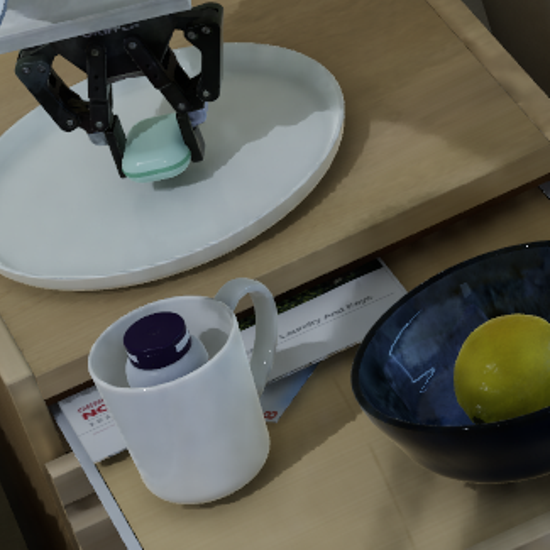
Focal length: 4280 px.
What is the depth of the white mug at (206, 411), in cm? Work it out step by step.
Real size ≈ 12.3 cm
Edge pixels: (169, 298), (233, 492)
Size in the image = √((233 − 169)² + (492 − 298)²) = 204 px
Distance = focal length × real size / size in the image = 4280 × 12.3 / 204 = 258.1 cm
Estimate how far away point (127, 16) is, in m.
2.601
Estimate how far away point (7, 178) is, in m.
2.848
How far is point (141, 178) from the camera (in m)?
2.747
